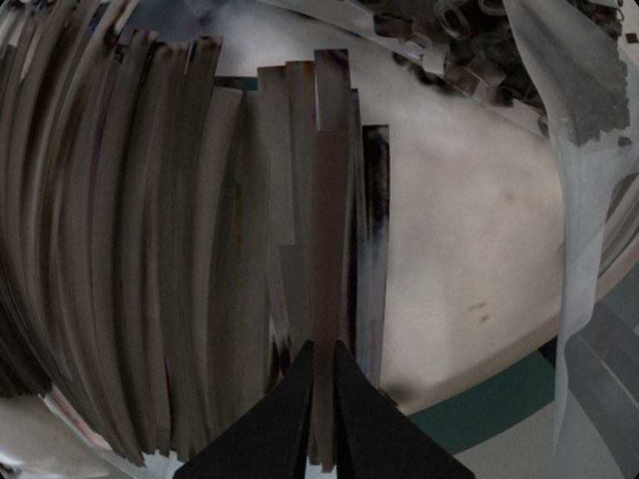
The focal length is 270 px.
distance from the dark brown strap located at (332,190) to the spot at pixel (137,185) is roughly 0.066 metres
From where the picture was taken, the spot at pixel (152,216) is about 0.084 metres away.
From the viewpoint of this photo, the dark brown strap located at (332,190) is 0.075 metres away.
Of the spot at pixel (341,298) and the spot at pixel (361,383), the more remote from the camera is the spot at pixel (341,298).
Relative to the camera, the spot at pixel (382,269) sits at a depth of 0.127 metres.
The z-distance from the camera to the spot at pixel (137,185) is 0.077 metres.
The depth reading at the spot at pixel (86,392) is 0.107 metres.
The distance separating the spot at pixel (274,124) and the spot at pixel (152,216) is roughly 0.054 metres.
